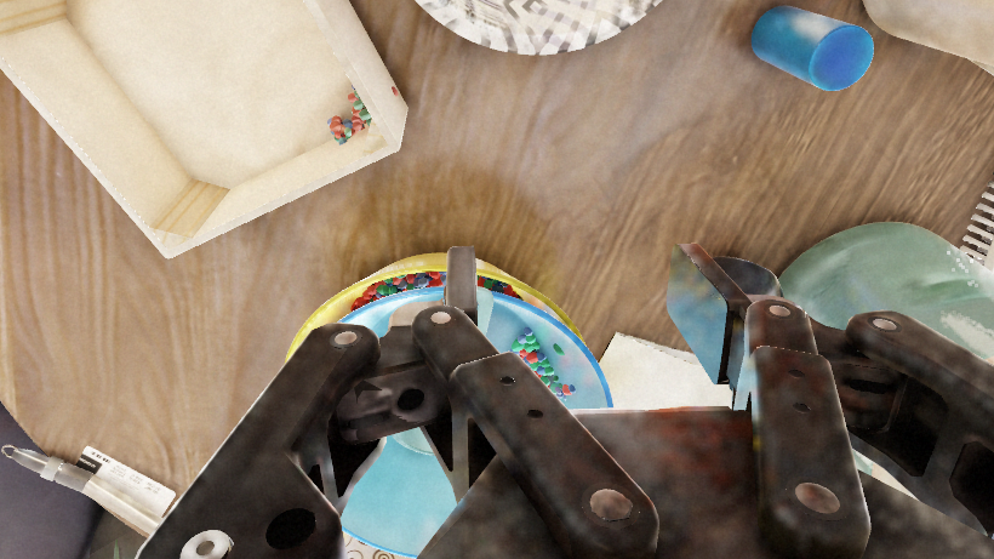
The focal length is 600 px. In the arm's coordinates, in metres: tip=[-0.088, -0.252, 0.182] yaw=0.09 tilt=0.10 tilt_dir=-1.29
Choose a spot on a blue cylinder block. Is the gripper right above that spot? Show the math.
Blue cylinder block: at (801, 34)
Spot straight below the gripper: (510, 93)
Gap right in the image ≈ 0.130 m
Gap up in the image ≈ 0.037 m
Image right, in the arm's axes = (cos(yaw), sin(yaw)) = (cos(0.09), sin(0.09)) = (0.996, 0.090)
Image up, in the arm's axes = (-sin(yaw), cos(yaw)) = (-0.090, 0.996)
Move = gap right × image right + gap up × image up = 0.130 × (0.996, 0.090) + 0.037 × (-0.090, 0.996) = (0.126, 0.049) m
Goal = tip + move = (-0.088, -0.252) + (0.126, 0.049) = (0.038, -0.203) m
Distance to move = √(0.126² + 0.049²) = 0.135 m
Lined up (within 0.02 m)? 0.135 ≥ 0.02, so no
